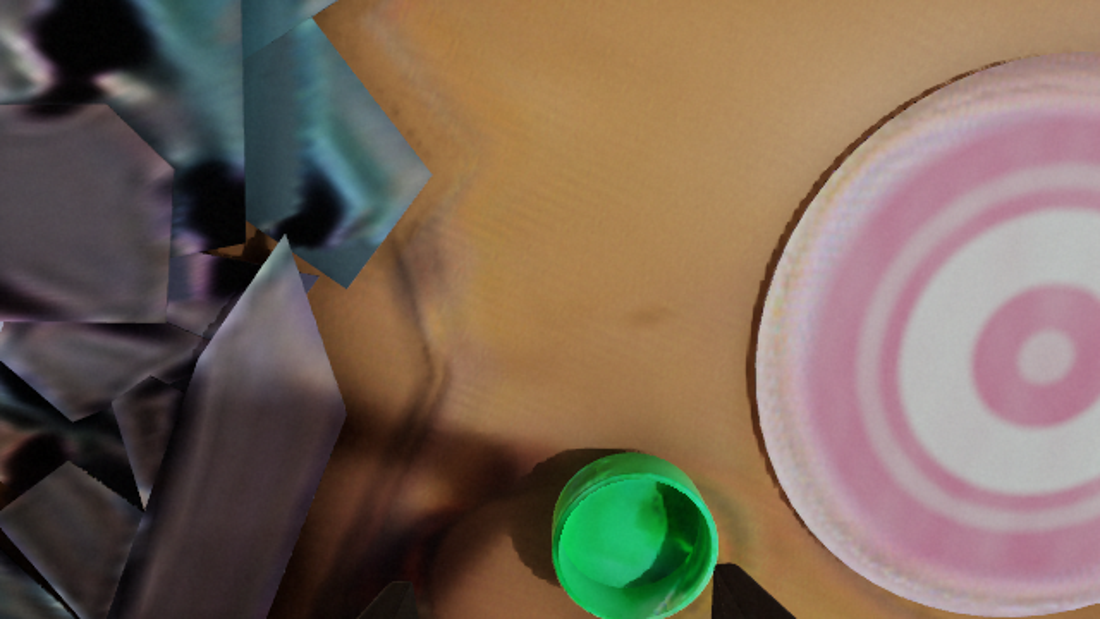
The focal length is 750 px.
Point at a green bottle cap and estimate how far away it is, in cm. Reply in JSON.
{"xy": [643, 568], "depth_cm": 14.7}
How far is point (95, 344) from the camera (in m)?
0.13
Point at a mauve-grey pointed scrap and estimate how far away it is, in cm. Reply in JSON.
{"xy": [239, 420], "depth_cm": 13.1}
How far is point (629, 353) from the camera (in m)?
0.14
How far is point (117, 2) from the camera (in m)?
0.12
